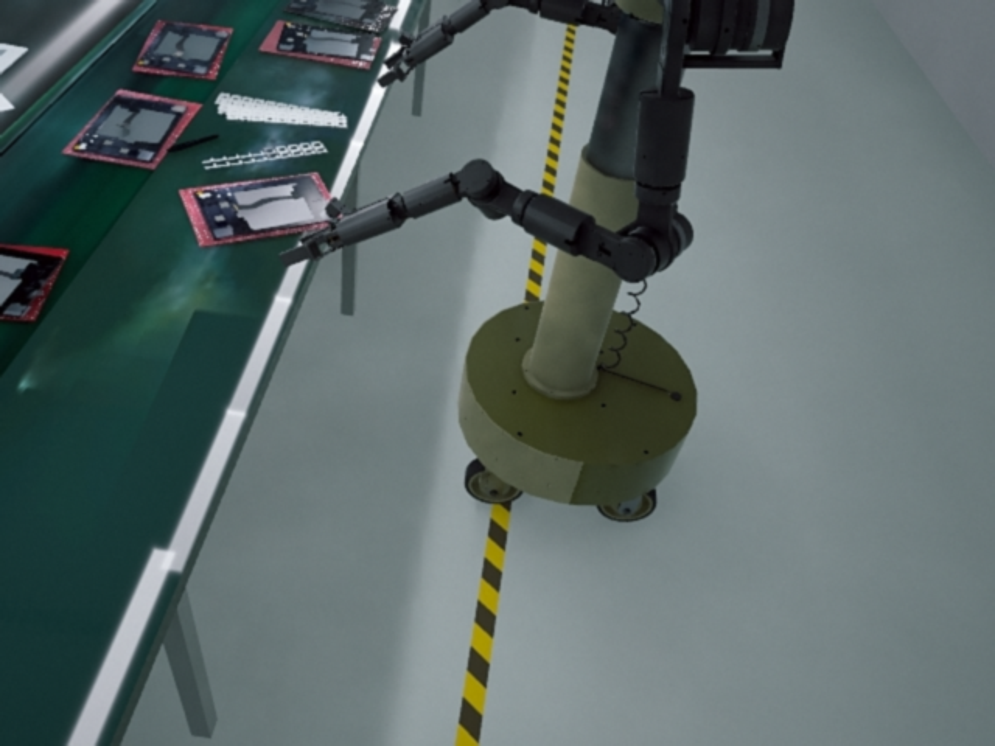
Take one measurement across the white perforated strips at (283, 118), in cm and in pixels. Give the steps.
True span ≈ 27.5 cm
Opposite edges: (227, 114), (347, 123)
Apparent span = √((347 - 227)² + (123 - 114)²) = 120 px
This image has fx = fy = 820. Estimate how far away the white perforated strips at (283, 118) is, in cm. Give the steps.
Depth = focal length × true span / apparent span = 820 × 27.5 / 120 = 187.9 cm
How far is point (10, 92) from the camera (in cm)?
184.5
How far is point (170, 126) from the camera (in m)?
1.837
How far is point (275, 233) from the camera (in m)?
1.621
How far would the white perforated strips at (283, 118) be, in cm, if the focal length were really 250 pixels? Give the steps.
Depth = focal length × true span / apparent span = 250 × 27.5 / 120 = 57.3 cm
